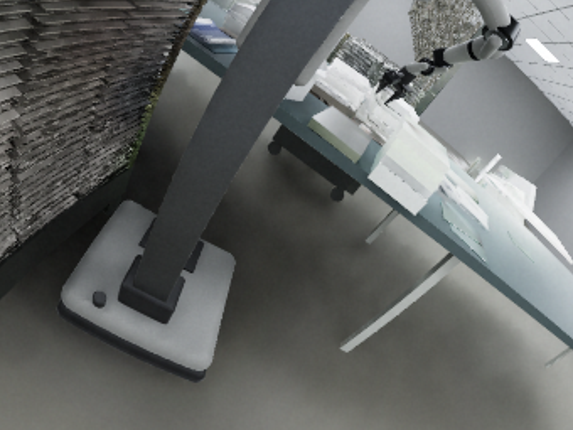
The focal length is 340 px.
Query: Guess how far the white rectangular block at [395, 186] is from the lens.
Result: 0.871 m
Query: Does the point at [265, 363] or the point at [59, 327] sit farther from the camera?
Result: the point at [265, 363]
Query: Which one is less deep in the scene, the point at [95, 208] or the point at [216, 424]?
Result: the point at [216, 424]
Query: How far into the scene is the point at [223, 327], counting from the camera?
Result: 1.211 m
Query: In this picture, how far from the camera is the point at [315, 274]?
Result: 1.712 m
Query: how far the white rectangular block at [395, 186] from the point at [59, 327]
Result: 1.091 m
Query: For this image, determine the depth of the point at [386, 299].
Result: 1.864 m
